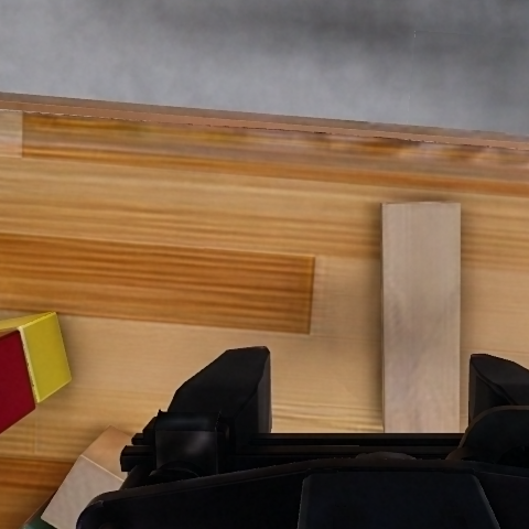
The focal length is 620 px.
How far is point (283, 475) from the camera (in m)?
0.100
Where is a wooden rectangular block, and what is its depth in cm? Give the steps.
Pixel: (409, 405)
Edge pixels: (381, 316), (460, 316)
Apparent size = 460 − 381 = 79 px
True size ≈ 3.0 cm
Distance from the camera = focal length × true size / apparent size = 620 × 3.0 / 79 = 23.5 cm
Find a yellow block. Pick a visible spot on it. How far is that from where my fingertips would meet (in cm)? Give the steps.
Where the fingertips would meet: at (369, 386), depth ≈ 16.6 cm
Yellow block: at (38, 337), depth ≈ 23.1 cm
Forward = object depth − fingertip depth = 23.1 − 16.6 = 6.5 cm
Right of the fingertips ≈ -11.9 cm
Down from the fingertips ≈ -0.5 cm
Distance = √(forward² + right² + down²) = √(6.5² + (-11.9)² + (-0.5)²) = 13.6 cm
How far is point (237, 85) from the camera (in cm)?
76.4
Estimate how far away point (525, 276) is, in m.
0.246
